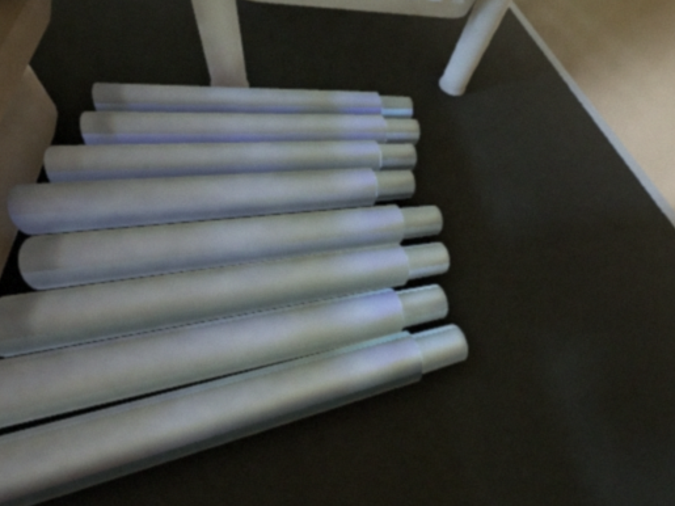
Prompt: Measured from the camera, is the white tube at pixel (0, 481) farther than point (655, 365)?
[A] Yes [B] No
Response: B

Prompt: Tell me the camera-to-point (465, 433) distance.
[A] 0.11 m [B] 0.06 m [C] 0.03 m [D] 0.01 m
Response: A

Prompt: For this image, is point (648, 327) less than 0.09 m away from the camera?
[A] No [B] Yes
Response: A

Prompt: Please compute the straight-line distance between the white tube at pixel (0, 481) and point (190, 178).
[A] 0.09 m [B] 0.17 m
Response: A

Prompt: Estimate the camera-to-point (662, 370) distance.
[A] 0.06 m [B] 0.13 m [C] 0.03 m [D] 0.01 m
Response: B

